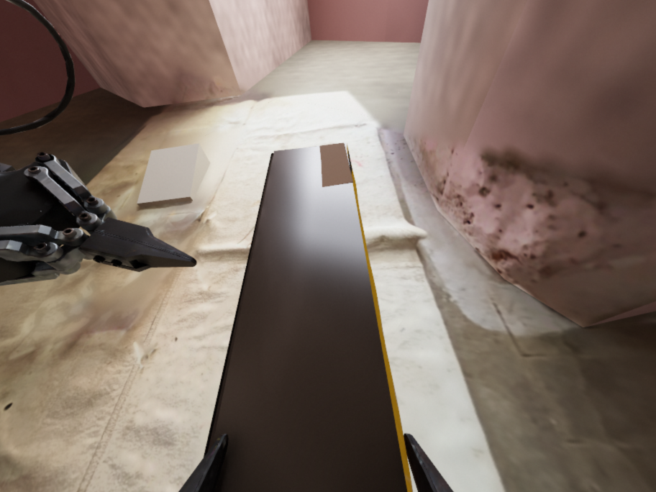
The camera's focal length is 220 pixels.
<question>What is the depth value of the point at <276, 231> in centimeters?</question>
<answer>17.3 centimeters.</answer>
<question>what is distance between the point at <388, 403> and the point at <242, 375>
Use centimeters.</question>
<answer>Best guess: 7.4 centimeters.</answer>
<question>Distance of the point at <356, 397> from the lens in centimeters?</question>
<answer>Maybe 10.6 centimeters.</answer>
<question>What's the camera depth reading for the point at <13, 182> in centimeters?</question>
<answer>About 12.5 centimeters.</answer>
